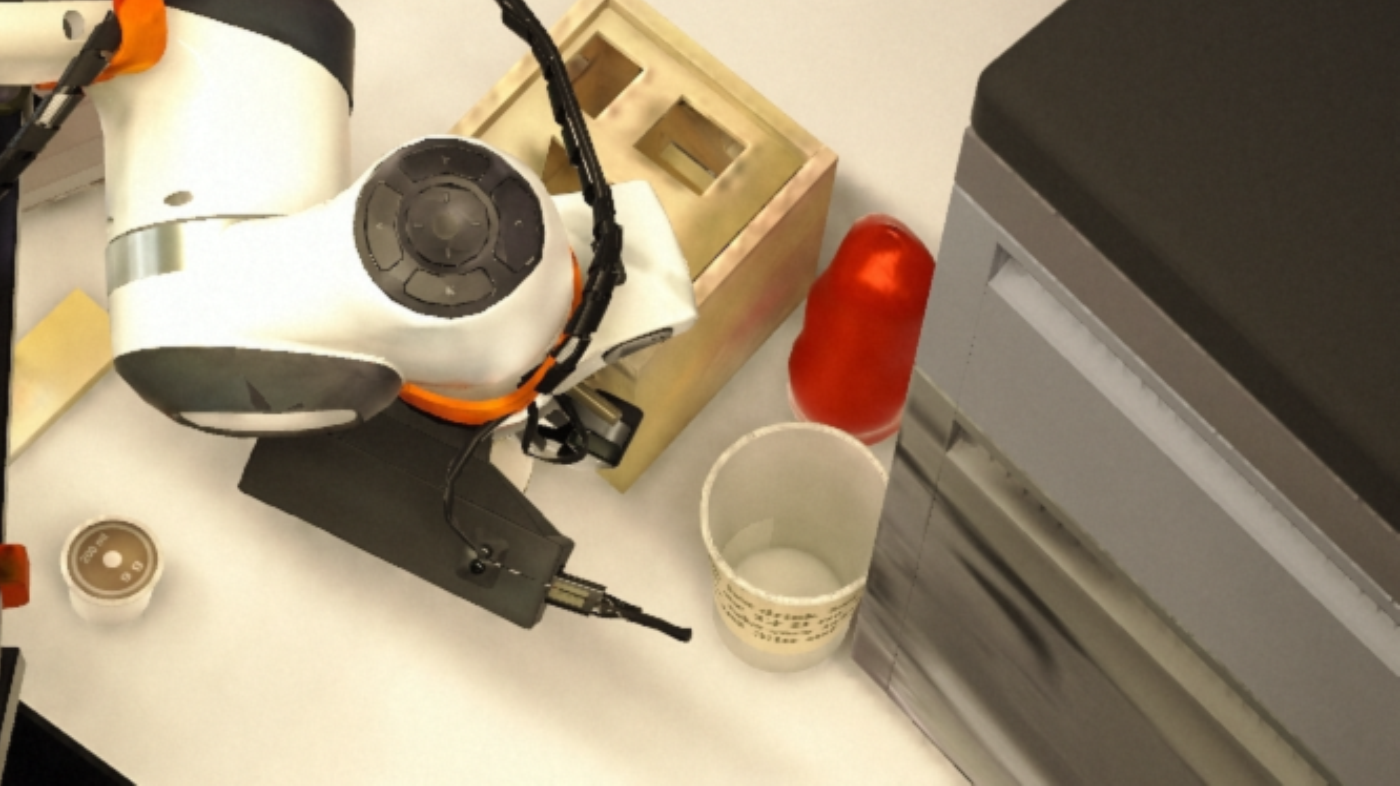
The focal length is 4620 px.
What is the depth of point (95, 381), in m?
2.18
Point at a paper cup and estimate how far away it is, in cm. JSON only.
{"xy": [768, 578], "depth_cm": 214.4}
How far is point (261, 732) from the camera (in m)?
2.11
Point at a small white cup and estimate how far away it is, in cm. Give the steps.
Pixel: (116, 566)
Edge pixels: (112, 515), (112, 625)
Apparent span = 625 − 515 = 110 px
True span ≈ 5.3 cm
Distance from the camera = focal length × true span / apparent span = 4620 × 5.3 / 110 = 222.6 cm
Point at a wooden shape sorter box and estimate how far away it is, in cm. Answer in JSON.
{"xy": [686, 373], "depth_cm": 211.0}
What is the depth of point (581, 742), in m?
2.11
